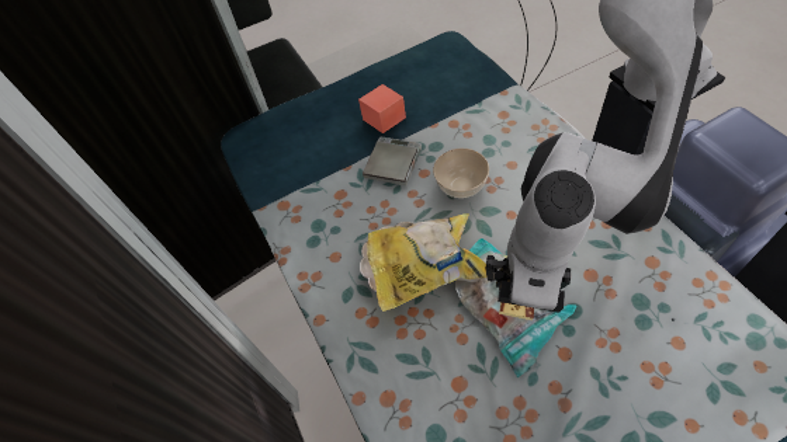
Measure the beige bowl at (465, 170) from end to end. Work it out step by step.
Actual size: about 11.9 cm
Edges: (432, 173), (488, 173)
Size in pixels = 488 - 432 = 56 px
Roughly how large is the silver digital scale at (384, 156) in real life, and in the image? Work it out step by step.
Actual size: about 10.5 cm
Edges: (369, 156), (414, 164)
Size in pixels = sqrt((414 - 369)^2 + (164 - 156)^2) = 46 px
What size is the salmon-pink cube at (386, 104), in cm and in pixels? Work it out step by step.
Actual size: about 11.0 cm
Edges: (364, 120), (401, 95)
Size in pixels = sqrt((401 - 364)^2 + (120 - 95)^2) = 45 px
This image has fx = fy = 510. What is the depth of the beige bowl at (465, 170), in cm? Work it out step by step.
Depth = focal length * actual size / size in pixels = 510 * 11.9 / 56 = 108.4 cm
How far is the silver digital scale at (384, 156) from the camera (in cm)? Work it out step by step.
Depth = focal length * actual size / size in pixels = 510 * 10.5 / 46 = 116.4 cm
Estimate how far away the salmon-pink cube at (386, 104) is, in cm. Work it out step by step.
Depth = focal length * actual size / size in pixels = 510 * 11.0 / 45 = 124.7 cm
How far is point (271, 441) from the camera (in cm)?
107.9
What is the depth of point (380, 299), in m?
0.915
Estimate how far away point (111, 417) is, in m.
0.507
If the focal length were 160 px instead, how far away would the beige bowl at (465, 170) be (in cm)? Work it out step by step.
Depth = focal length * actual size / size in pixels = 160 * 11.9 / 56 = 34.0 cm
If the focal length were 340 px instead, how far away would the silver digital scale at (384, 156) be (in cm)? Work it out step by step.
Depth = focal length * actual size / size in pixels = 340 * 10.5 / 46 = 77.6 cm
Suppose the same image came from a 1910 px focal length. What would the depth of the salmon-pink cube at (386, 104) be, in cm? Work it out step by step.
Depth = focal length * actual size / size in pixels = 1910 * 11.0 / 45 = 466.9 cm
